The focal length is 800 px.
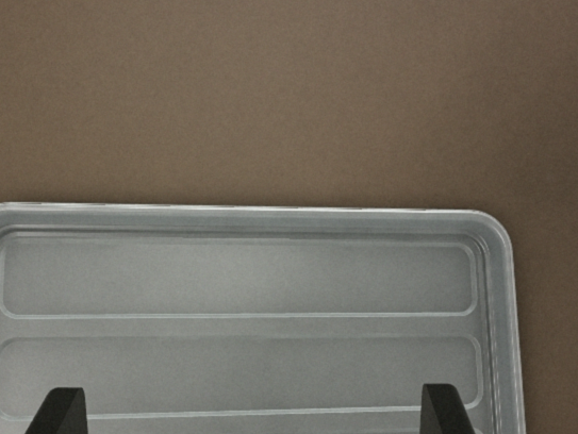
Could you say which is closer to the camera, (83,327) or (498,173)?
(83,327)

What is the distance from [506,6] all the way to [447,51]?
4.1cm

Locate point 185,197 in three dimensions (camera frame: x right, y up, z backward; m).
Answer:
(-0.046, 0.009, -0.360)

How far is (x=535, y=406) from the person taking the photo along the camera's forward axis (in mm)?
367

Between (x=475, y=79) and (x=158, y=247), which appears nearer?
(x=158, y=247)

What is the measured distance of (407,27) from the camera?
39.6 cm

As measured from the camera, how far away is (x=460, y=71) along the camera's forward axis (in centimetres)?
39.6

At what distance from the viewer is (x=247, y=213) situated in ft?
1.14

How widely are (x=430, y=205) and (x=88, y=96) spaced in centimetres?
16.5

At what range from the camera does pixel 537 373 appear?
1.217 ft

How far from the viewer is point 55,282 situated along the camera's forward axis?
13.46 inches

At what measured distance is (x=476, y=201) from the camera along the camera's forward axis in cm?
38.3

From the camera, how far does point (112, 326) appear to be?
1.117 ft

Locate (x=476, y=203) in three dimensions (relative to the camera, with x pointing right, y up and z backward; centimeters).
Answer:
(8.9, 0.6, -38.3)

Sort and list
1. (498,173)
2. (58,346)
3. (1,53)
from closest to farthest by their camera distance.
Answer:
(58,346), (1,53), (498,173)

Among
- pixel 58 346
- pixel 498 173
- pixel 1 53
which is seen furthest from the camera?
pixel 498 173

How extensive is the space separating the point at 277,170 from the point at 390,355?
0.10 meters

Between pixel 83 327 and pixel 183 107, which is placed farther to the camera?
pixel 183 107

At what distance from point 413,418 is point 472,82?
164mm

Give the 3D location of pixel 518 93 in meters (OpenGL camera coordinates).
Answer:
(0.114, 0.061, -0.399)

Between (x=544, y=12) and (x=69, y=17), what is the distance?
9.21 inches

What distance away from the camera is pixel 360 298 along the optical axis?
0.36 meters

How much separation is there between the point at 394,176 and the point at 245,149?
0.07 meters
